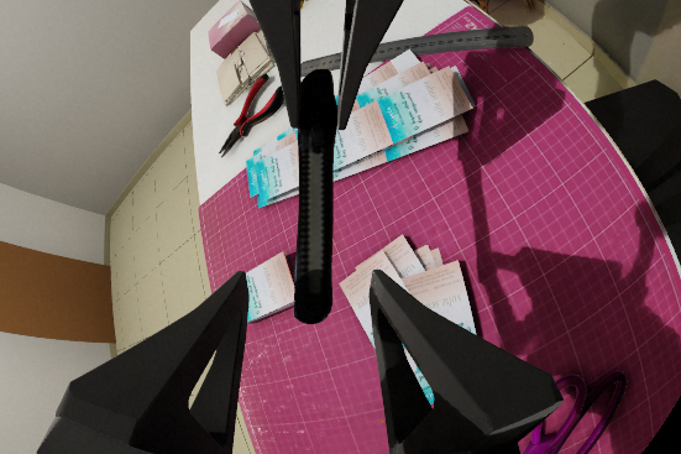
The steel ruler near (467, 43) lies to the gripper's right.
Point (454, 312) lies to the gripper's right.
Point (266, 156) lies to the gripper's left.
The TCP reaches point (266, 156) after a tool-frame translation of 4.7 cm to the left, 3.8 cm down and 24.6 cm forward.
